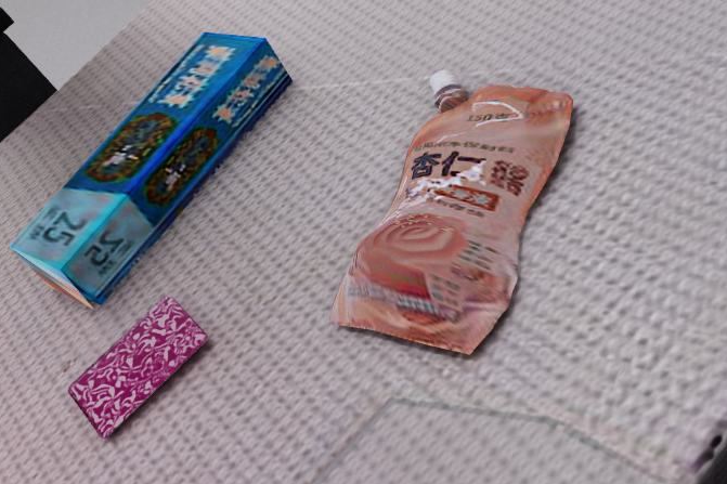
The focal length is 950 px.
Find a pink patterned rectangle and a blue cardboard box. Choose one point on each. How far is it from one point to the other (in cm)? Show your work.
Pink patterned rectangle: pixel (169, 342), depth ≈ 59.8 cm
Blue cardboard box: pixel (70, 245), depth ≈ 62.5 cm
Difference across the image ≈ 9.5 cm
Depth difference = 62.5 - 59.8 = 2.7 cm
Distance = √(difference across the image² + depth difference²) = √(9.5² + 2.7²) = 9.9 cm
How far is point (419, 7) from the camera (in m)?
0.71
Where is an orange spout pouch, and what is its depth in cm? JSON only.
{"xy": [409, 261], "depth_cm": 53.0}
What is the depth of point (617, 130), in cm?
56.7
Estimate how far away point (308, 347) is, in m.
0.56
